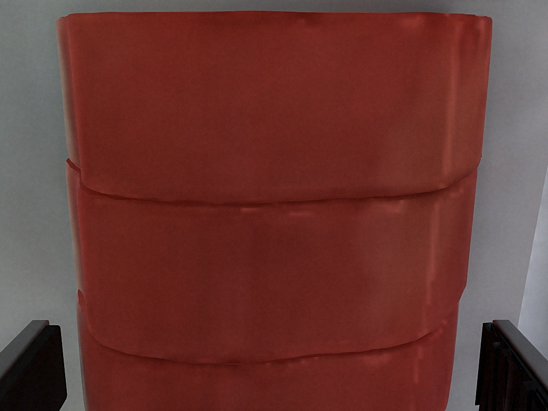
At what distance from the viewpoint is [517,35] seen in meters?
0.162

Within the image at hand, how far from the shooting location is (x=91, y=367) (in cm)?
12.2

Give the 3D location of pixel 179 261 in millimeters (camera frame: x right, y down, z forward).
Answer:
(-16, 10, 106)

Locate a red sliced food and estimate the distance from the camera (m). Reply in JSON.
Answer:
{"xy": [348, 118], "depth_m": 0.102}

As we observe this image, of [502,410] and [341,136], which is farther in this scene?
[502,410]

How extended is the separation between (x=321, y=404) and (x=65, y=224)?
0.099 m

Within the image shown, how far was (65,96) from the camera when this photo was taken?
0.129 meters

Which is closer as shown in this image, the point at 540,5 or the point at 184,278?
the point at 184,278

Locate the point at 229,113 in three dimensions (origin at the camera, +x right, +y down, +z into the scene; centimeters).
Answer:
(-0.7, -1.5, 9.8)

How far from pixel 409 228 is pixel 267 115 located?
0.033 meters

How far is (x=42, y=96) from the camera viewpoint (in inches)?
6.67

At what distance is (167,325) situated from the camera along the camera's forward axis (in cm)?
11.0

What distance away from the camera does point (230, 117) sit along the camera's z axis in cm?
9.9

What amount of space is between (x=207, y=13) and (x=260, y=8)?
0.071m

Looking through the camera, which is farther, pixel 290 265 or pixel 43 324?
pixel 43 324

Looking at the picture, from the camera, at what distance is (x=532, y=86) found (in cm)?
16.4

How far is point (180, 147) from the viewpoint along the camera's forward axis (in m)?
0.101
